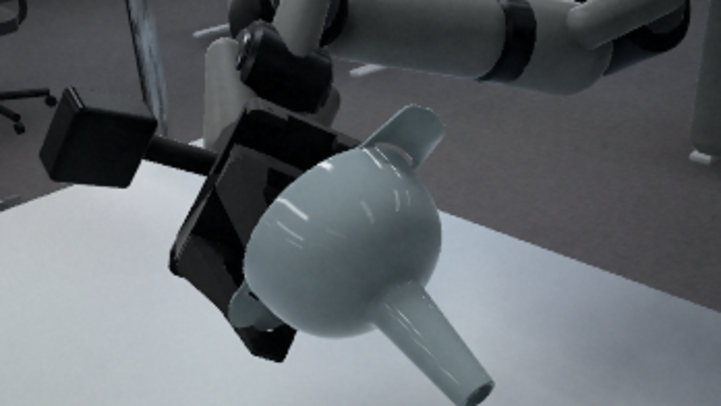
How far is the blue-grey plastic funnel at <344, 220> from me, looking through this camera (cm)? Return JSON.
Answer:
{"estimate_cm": 26.1}
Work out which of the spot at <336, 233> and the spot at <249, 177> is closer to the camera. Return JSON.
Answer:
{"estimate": "spot at <336, 233>"}
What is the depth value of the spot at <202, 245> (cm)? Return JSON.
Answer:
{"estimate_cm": 35.4}
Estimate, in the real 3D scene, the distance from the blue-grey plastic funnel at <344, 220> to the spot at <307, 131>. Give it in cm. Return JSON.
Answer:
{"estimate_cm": 11.5}
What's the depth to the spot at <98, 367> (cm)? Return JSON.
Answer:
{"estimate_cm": 70.0}
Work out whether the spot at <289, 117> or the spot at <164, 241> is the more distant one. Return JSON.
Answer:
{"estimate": "spot at <164, 241>"}
